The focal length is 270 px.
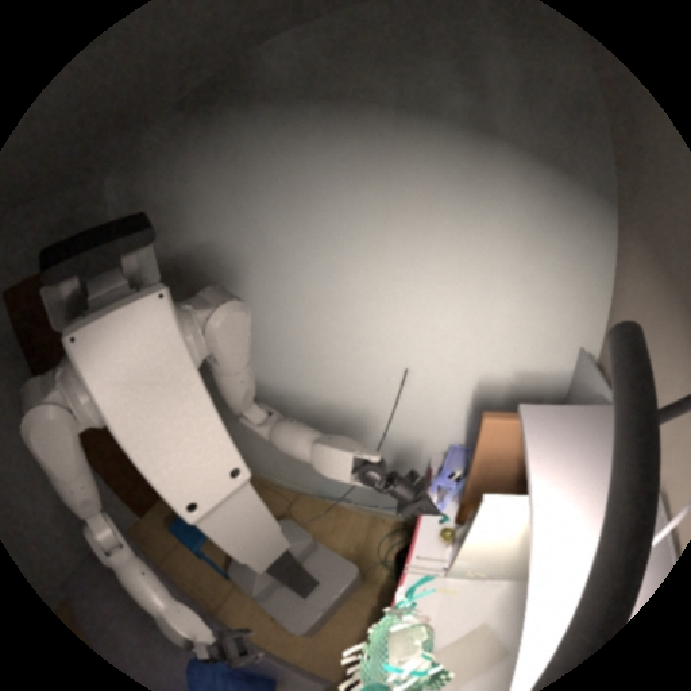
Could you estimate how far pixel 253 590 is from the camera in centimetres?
85.7

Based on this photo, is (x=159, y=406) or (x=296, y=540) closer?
(x=159, y=406)

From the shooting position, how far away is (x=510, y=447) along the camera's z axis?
0.53 m

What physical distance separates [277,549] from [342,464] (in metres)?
0.44

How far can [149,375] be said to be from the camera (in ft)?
1.09

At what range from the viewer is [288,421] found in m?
0.75

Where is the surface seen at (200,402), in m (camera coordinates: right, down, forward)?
(-0.245, 0.097, 0.409)

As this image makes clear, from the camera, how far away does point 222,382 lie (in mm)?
635

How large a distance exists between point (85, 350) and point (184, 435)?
0.707ft

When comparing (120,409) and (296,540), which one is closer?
(120,409)

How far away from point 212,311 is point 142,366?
199mm

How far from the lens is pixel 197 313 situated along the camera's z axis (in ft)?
1.53

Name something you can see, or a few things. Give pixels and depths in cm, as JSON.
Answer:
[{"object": "blue stool", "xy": [185, 535], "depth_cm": 107.9}]

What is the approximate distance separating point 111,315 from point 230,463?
1.145ft

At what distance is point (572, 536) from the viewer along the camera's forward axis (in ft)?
0.76

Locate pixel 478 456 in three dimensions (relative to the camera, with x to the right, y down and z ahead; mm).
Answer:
(329, 275, 581)

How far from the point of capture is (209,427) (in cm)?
42.8

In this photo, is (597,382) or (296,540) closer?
(597,382)
